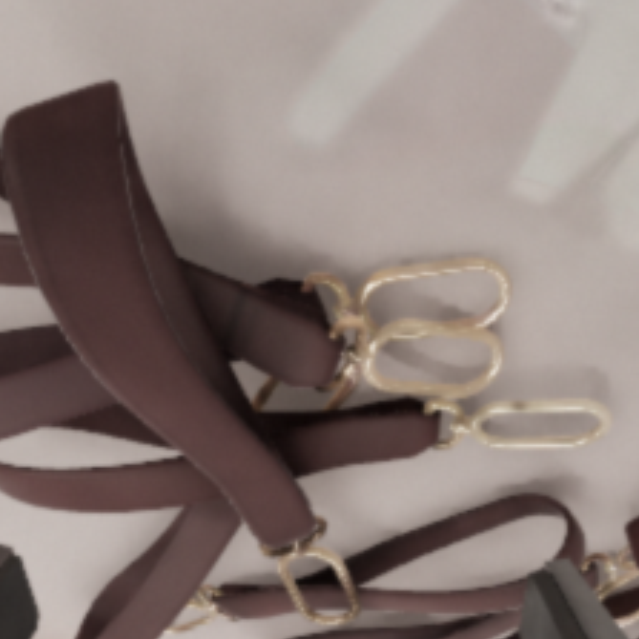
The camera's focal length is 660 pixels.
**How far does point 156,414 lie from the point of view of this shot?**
147 mm.

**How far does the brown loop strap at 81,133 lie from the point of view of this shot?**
92 mm.

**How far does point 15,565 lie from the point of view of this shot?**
95 mm.

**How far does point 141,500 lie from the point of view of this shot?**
189 mm.

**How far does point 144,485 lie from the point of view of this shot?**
186 mm.

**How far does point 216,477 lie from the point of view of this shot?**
176 mm.

